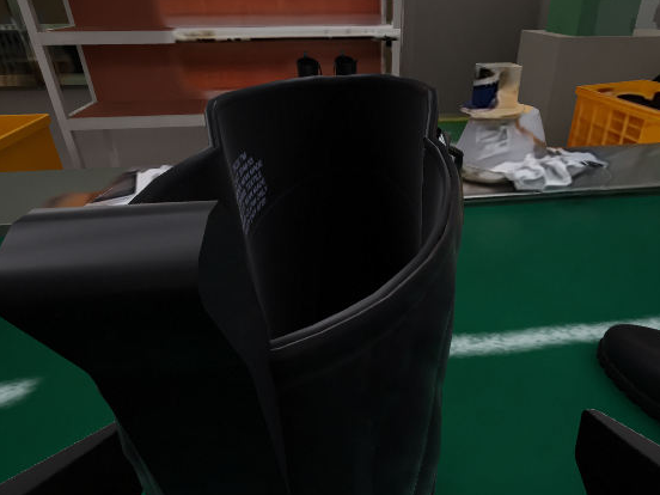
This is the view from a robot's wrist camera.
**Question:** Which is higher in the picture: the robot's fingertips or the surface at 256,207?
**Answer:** The surface at 256,207.

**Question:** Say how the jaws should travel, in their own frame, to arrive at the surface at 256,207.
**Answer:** Left 3 centimeters, up 4 centimeters and forward 5 centimeters.

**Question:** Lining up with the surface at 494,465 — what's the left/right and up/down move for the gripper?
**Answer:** Right 11 centimeters and down 23 centimeters.

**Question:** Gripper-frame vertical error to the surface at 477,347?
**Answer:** Down 21 centimeters.

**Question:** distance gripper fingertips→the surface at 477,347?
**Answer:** Roughly 42 centimeters.

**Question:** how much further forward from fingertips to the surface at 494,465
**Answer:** Roughly 20 centimeters.

